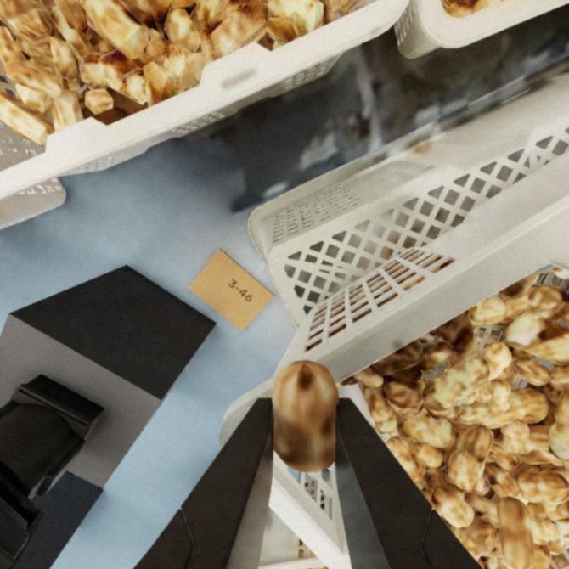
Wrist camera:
Q: depth from camera for pixel (93, 554)
(Unit: inches)
A: 25.0
Q: Depth reading at the short brown rounded cylinder @ (299, 395), in inches?
A: 2.9
Q: I'd like the distance from the camera to pixel (180, 137). (Unit: inches)
A: 16.3
Q: I want to know how far pixel (388, 61) is from the camera. (Unit: inches)
A: 14.9
